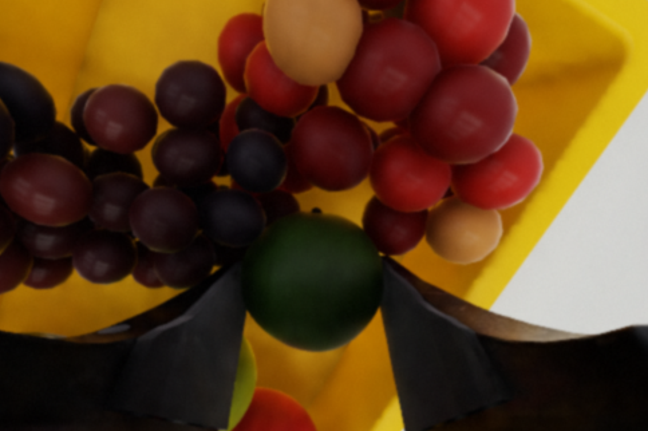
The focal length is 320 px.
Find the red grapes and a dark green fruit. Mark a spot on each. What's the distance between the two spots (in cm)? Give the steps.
Red grapes: pixel (437, 105), depth ≈ 8.6 cm
Dark green fruit: pixel (330, 280), depth ≈ 11.1 cm
Offset in the image plane ≈ 5.7 cm
Depth offset = 11.1 - 8.6 = 2.5 cm
Straight-line distance = sqrt(offset in the image plane^2 + depth offset^2) = sqrt(5.7^2 + 2.5^2) = 6.2 cm
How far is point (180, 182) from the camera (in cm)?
11.3
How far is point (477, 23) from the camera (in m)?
0.08
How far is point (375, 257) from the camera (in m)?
0.12
